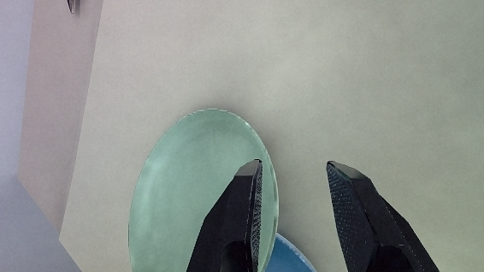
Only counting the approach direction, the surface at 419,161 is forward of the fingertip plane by 2.3 in.
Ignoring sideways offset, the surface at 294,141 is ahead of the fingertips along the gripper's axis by 3.8 in.
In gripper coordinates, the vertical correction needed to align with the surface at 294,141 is 1.5 in down.
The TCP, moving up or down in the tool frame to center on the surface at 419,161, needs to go 1.3 in down.
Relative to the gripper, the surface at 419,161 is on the right.
